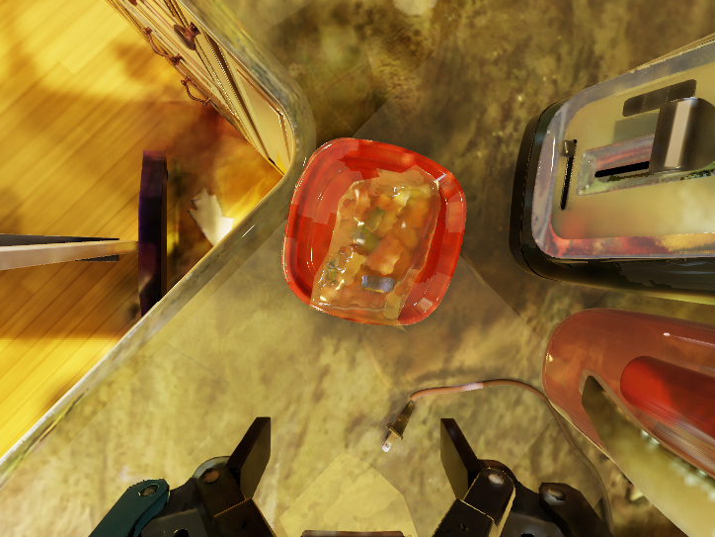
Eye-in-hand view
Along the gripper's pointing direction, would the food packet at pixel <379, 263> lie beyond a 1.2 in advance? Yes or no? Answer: Yes.
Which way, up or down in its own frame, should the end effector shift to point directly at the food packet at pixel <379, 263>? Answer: Up.
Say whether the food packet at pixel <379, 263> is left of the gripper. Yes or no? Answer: No.
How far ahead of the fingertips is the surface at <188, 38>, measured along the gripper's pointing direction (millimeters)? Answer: Approximately 181 mm.
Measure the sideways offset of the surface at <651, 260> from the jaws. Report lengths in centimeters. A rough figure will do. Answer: 18 cm right.
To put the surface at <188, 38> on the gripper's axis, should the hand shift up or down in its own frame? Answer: Up.
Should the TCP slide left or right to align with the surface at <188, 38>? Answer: Left.
